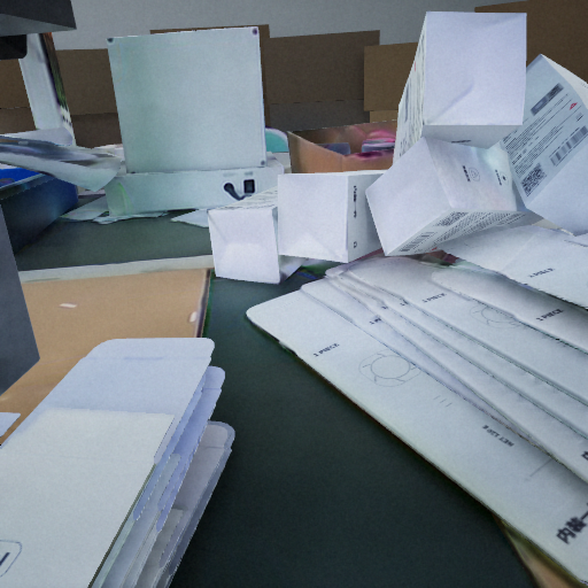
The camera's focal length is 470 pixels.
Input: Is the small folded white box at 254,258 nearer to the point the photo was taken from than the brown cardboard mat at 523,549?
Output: no
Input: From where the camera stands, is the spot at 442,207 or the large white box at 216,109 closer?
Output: the spot at 442,207
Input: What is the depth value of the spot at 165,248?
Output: ~0.514 meters
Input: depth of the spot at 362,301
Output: ~0.311 meters
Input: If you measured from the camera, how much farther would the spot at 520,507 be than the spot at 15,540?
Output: ~0.037 meters
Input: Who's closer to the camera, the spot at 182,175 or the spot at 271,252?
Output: the spot at 271,252
